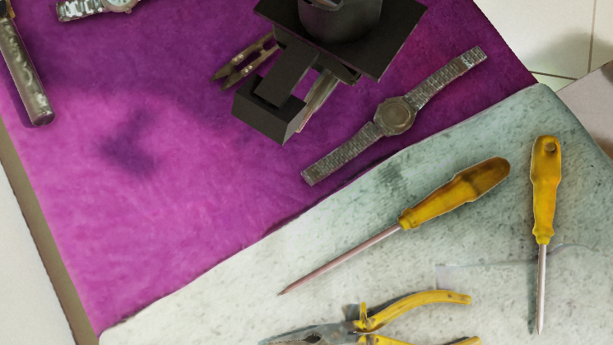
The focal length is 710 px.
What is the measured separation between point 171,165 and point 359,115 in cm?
17.5

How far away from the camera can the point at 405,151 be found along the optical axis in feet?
2.030

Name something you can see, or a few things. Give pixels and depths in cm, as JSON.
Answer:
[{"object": "silver watch", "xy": [390, 109], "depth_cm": 63.1}, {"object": "long yellow screwdriver", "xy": [424, 210], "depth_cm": 58.8}, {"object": "yellow needle nose pliers", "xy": [335, 331], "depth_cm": 56.6}, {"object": "thread snips", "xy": [225, 71], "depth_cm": 65.4}]

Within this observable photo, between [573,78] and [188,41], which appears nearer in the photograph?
[188,41]

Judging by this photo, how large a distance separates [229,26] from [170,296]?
0.855 feet

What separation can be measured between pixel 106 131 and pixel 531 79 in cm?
38.7

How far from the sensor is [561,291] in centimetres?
58.6

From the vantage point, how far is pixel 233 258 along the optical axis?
0.597m

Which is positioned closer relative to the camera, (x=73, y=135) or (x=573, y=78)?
(x=73, y=135)

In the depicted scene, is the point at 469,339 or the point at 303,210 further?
the point at 303,210

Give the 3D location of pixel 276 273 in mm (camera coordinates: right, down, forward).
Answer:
(-26, 84, 594)

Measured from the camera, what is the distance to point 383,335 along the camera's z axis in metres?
0.578

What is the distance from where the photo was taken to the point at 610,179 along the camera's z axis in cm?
61.5

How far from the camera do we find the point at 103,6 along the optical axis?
0.680 m

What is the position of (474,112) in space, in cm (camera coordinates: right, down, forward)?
(14.7, -5.3, 63.8)

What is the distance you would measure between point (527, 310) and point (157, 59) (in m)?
0.389

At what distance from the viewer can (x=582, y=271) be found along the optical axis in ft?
1.938

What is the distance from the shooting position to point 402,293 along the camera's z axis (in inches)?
23.14
